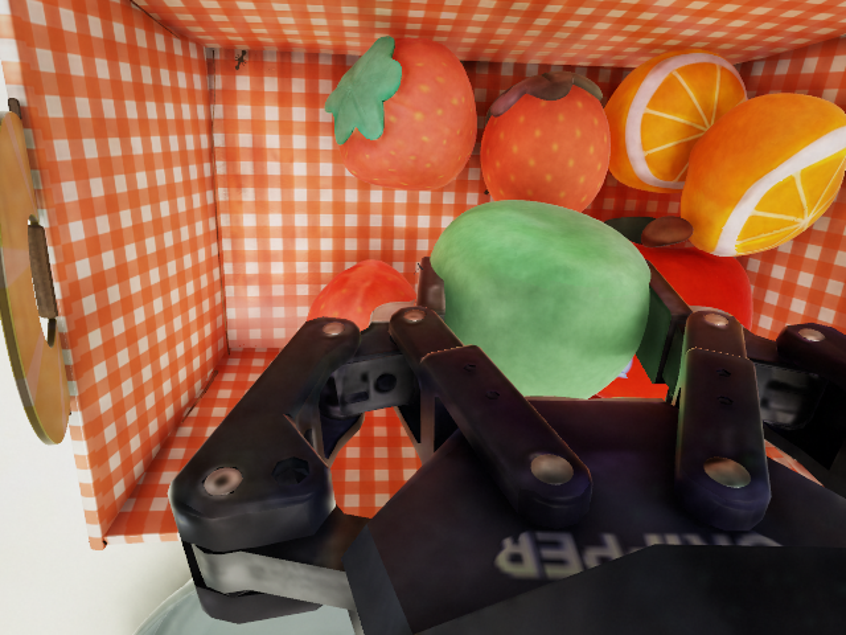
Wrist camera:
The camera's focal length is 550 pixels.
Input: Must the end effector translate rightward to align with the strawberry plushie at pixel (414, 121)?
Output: Nope
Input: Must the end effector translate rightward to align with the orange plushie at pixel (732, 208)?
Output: Yep
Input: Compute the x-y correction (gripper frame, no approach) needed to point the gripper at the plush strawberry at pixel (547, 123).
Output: 0.3 in to the right and 1.6 in up
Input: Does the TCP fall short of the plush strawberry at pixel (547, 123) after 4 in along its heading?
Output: Nope
